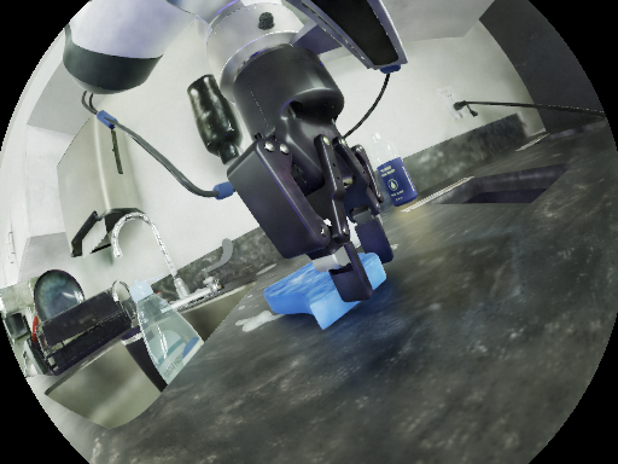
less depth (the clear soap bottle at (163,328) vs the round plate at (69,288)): The clear soap bottle
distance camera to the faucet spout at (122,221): 44 cm
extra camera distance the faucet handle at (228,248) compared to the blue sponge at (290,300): 36 cm
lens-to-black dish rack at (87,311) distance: 43 cm
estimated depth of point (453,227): 18 cm
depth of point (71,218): 42 cm
